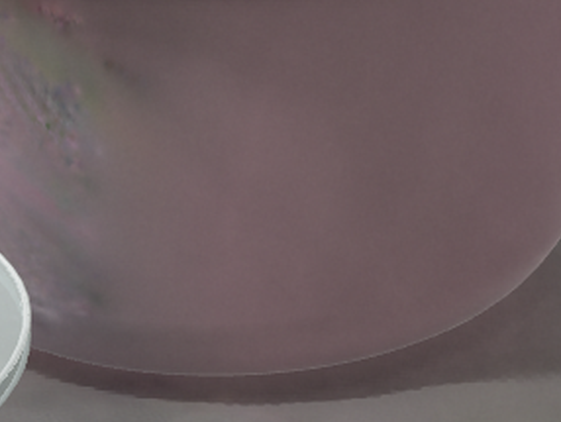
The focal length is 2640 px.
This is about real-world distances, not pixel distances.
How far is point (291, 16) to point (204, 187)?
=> Roughly 56 millimeters.
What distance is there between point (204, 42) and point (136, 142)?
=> Roughly 36 millimeters.
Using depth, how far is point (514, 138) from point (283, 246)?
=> Roughly 71 millimeters.
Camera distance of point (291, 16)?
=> Roughly 659 millimeters.
